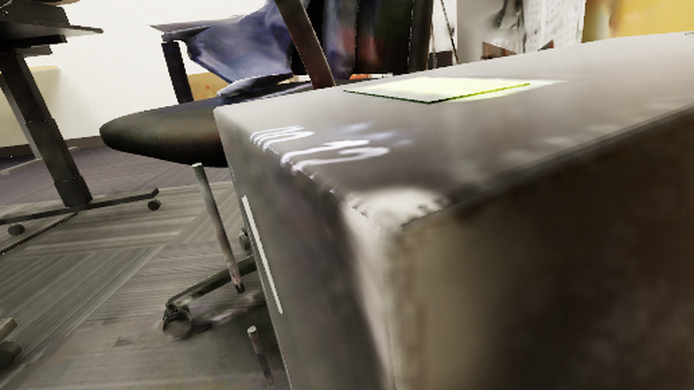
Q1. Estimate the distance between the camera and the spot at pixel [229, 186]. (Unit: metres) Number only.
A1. 1.727

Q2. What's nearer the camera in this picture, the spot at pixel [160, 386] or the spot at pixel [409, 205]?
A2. spot at pixel [409, 205]

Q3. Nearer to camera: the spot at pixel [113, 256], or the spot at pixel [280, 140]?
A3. spot at pixel [280, 140]

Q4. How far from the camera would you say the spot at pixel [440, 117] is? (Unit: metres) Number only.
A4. 0.120

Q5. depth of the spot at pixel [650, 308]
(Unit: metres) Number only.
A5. 0.112

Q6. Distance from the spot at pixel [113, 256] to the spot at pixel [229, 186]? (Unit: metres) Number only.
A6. 0.595

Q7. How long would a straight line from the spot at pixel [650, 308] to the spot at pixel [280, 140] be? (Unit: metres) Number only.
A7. 0.141

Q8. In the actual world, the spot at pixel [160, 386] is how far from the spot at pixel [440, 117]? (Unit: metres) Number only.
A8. 0.795

